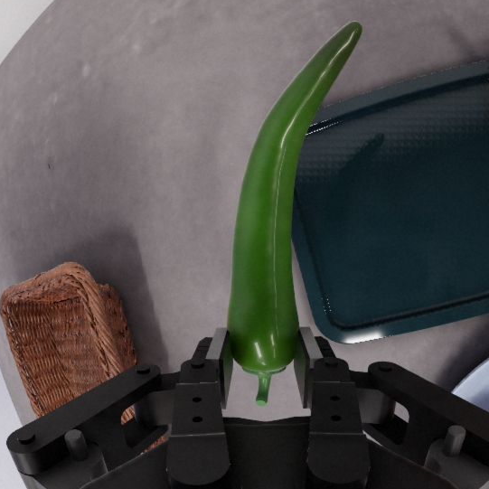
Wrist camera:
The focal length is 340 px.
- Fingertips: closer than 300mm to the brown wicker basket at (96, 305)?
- Yes.
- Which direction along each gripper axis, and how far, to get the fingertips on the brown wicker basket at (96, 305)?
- Left 131mm; down 10mm; forward 96mm.
